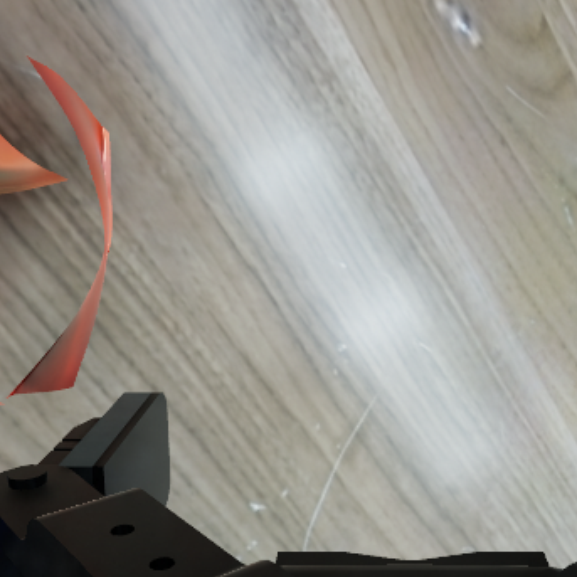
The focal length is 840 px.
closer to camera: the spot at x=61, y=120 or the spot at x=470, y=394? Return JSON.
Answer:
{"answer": "spot at x=61, y=120"}
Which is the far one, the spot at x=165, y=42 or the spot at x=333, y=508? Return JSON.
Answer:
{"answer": "spot at x=333, y=508"}
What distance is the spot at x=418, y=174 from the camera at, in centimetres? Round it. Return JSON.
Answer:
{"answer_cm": 34}
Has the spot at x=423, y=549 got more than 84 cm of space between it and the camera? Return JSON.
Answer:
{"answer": false}
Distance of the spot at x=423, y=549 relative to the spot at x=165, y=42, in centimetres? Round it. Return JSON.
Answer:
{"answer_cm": 24}
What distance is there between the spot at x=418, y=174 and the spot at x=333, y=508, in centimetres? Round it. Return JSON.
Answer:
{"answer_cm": 14}
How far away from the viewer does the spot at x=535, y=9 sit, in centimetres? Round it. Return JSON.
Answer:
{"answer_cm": 33}
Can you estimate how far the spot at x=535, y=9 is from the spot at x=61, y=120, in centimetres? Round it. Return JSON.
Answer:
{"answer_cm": 19}
